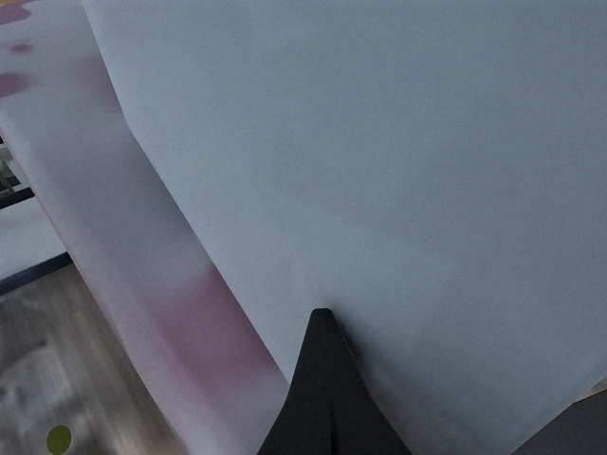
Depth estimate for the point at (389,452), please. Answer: That's 2.3 inches.
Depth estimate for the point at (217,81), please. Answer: That's 4.1 inches.
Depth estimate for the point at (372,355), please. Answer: That's 3.6 inches.
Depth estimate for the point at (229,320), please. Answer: That's 9.2 inches.
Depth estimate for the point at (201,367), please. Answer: That's 8.5 inches.
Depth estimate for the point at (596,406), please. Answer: That's 27.1 inches.
